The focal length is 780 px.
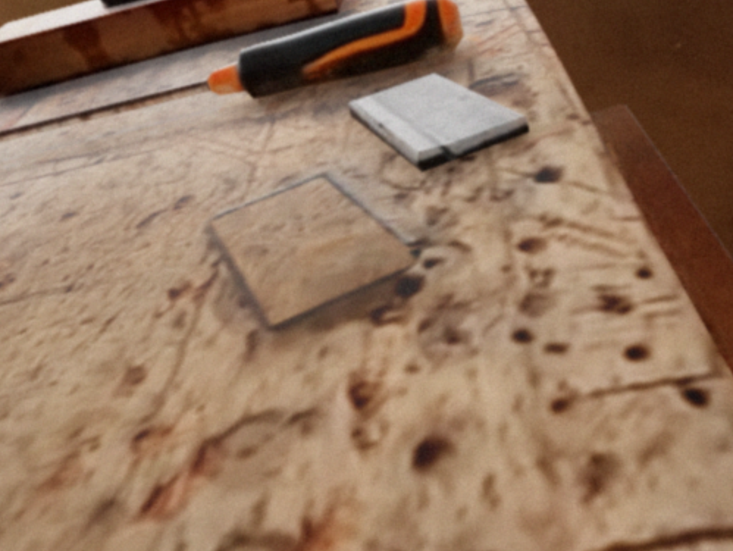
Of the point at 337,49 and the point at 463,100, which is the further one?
the point at 337,49

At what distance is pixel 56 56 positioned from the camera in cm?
56.3

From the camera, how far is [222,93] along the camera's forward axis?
16.72 inches

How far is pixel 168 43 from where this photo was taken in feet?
1.822

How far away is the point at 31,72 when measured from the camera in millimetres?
570

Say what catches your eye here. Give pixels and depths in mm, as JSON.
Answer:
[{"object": "orange black screwdriver", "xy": [435, 16], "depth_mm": 389}, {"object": "grey metal block", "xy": [438, 124], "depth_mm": 318}]

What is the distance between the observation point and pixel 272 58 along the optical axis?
1.333 feet

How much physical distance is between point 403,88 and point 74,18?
319mm

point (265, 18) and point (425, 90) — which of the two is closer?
point (425, 90)

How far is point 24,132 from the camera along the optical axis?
0.447m

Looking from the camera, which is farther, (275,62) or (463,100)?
(275,62)

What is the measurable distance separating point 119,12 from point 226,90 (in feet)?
0.579

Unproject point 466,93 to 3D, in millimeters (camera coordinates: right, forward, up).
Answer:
(43, 339, 79)

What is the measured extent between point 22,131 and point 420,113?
9.74 inches

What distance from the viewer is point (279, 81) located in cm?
41.1

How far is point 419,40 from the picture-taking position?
1.288 feet

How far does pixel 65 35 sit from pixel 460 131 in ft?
1.213

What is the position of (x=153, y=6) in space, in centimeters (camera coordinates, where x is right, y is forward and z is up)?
(-14.7, 54.1, 18.6)
